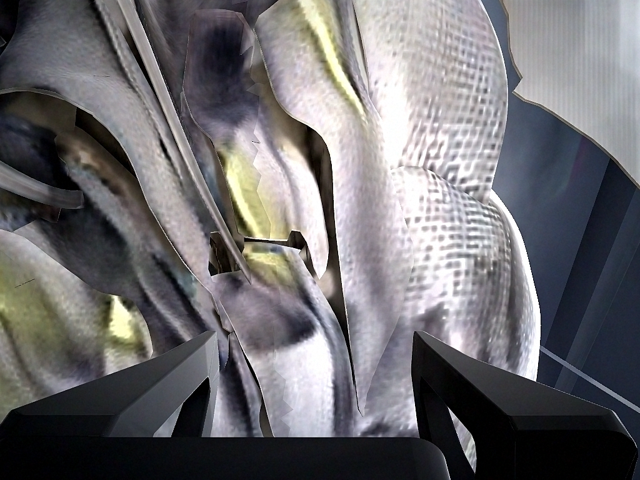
From the lens, the spot at pixel <444, 132> is about 278 millimetres away.
Relative to the camera, the spot at pixel <594, 129> sits at a depth of 282 millimetres.
A string stretched from the spot at pixel <62, 74> to the spot at pixel <348, 380> would measure 200 millimetres.
